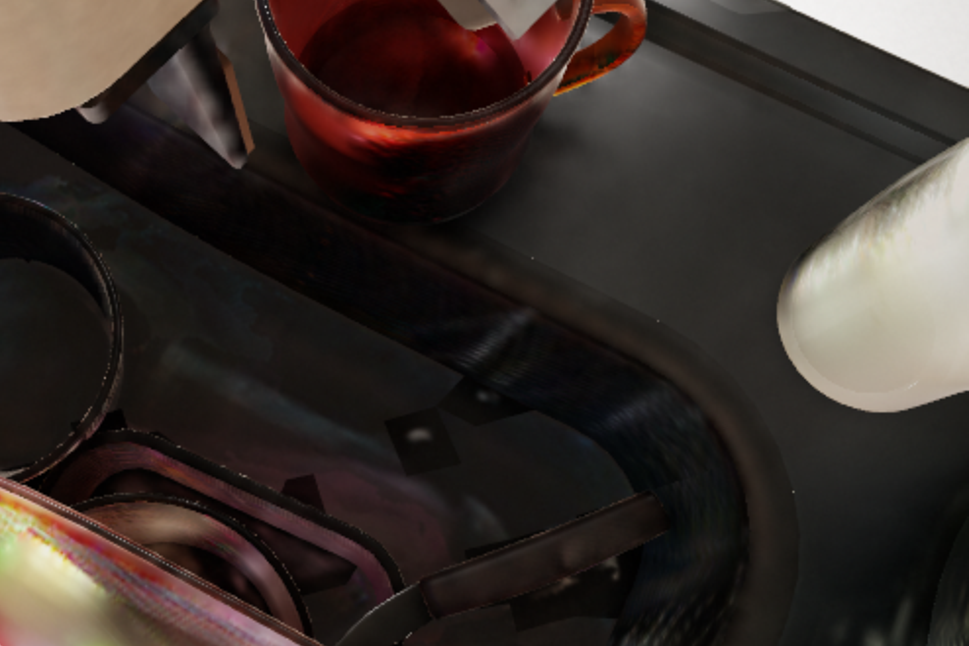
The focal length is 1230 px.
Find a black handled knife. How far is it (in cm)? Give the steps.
Pixel: (407, 611)
Endpoints: (339, 641), (662, 508)
Size in pixels = √((662 - 339)² + (641 - 508)²) = 349 px
Actual size ≈ 12.3 cm
Distance = focal length · actual size / size in pixels = 1230 · 12.3 / 349 = 43.3 cm
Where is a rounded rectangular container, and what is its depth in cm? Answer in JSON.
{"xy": [236, 493], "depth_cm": 46.0}
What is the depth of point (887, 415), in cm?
39.2
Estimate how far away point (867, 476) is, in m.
0.386
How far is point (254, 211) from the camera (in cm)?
45.0
